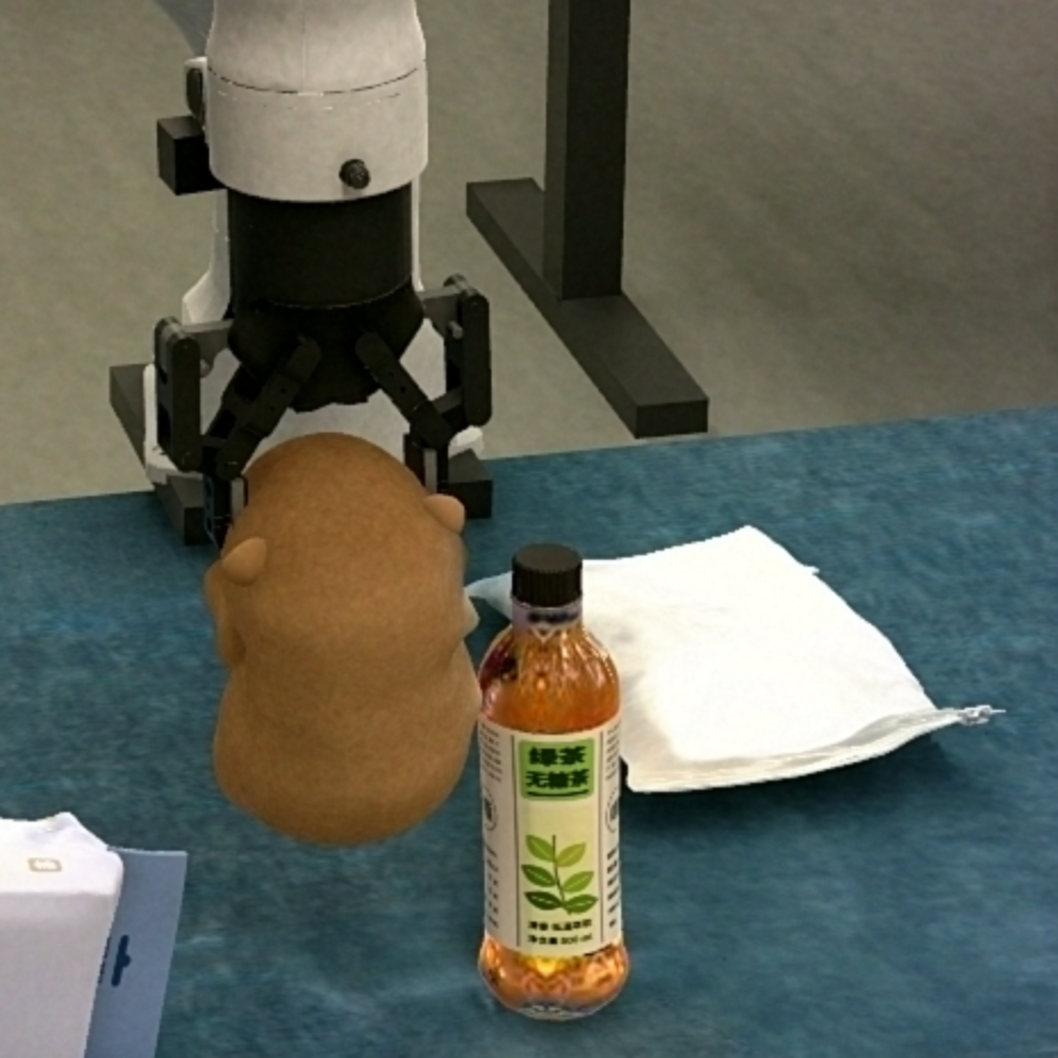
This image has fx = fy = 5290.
### Looking at the bottle seen at [540, 672], how wide is it?
[1] 0.06 m
[2] 0.10 m
1

### Let me know the length of the brown plush toy.
[1] 0.18 m
[2] 0.11 m
1

### What would the bottle seen at [540, 672] measure tip to tip?
[1] 0.19 m
[2] 0.28 m
1

### Between the brown plush toy and the white pouch, what's closest to the camera?
[1] the brown plush toy
[2] the white pouch
1

